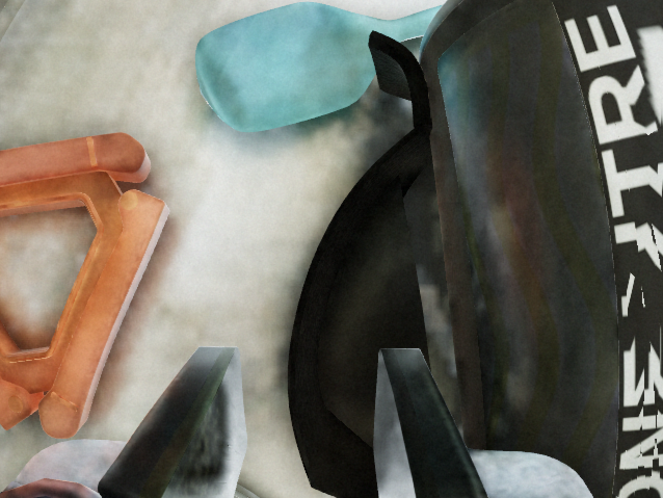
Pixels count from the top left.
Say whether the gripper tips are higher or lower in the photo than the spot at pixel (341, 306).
In the photo, the gripper tips appear lower than the spot at pixel (341, 306).

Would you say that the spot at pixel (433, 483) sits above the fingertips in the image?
No.

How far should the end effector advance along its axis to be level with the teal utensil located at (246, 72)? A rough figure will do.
That'd be 6 cm.

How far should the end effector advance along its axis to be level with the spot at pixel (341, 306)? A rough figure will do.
That'd be 5 cm.

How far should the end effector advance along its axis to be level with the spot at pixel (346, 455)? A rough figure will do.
That'd be 3 cm.

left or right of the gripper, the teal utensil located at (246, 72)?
Left, as far as I can tell.

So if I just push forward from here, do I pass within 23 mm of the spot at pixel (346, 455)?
no

